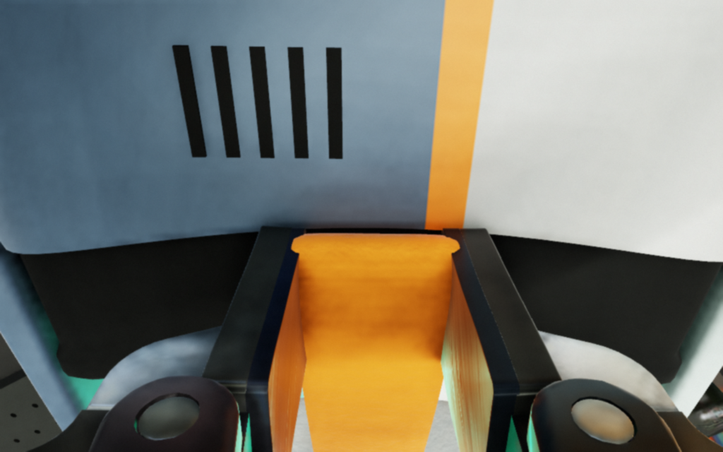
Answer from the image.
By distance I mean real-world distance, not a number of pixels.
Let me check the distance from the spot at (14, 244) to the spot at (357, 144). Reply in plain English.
roughly 6.9 cm

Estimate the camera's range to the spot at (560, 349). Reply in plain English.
About 6.4 cm from the camera.

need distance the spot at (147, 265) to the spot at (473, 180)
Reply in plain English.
I get 5.8 cm.

